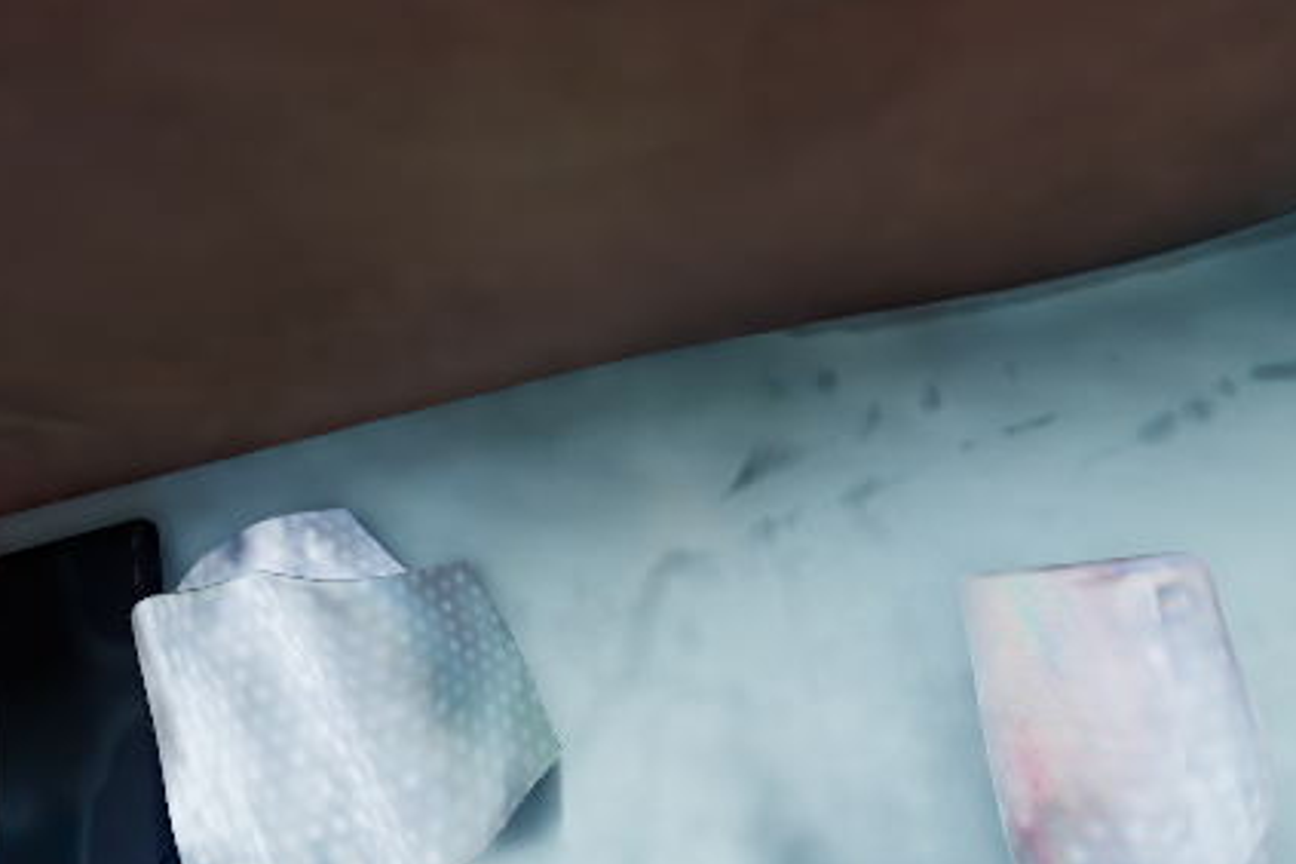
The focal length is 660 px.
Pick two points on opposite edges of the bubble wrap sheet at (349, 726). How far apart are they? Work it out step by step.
Physical size ≈ 14.8 cm
Edge pixels: (162, 768), (535, 686)
Size in pixels = √((535 − 162)² + (768 − 686)²) = 382 px
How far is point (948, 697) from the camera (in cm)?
26.0
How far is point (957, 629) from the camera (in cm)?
26.6
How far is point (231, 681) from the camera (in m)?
0.24
